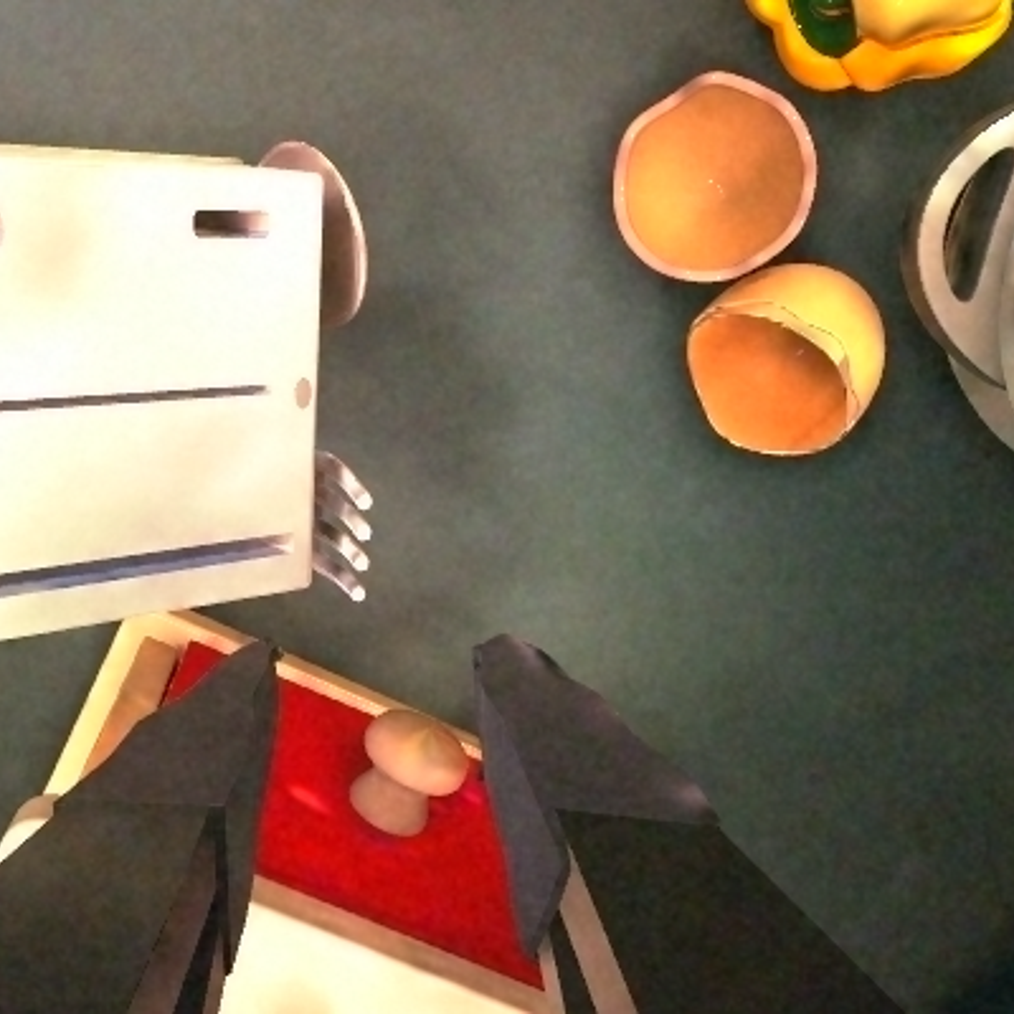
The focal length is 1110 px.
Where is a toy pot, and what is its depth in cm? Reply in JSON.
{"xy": [1012, 160], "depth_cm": 22.4}
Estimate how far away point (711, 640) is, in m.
0.303
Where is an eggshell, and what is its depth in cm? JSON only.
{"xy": [822, 328], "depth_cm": 23.8}
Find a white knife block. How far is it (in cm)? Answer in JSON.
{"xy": [110, 462], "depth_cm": 16.4}
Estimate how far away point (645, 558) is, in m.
0.296
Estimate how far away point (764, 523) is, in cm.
29.4
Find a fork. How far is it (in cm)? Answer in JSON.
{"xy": [346, 508], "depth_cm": 19.6}
